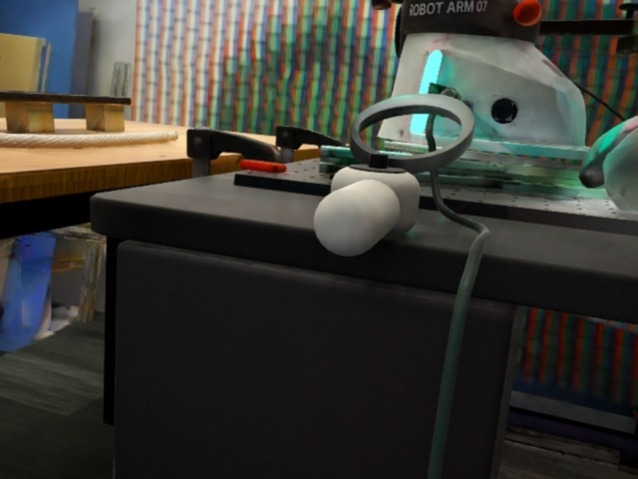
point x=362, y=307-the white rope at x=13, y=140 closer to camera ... Point x=362, y=307
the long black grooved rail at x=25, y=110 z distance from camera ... 93 centimetres
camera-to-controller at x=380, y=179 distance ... 38 centimetres
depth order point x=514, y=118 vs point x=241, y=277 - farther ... Point x=514, y=118
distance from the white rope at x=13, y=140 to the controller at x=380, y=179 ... 50 centimetres
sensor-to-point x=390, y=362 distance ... 39 centimetres
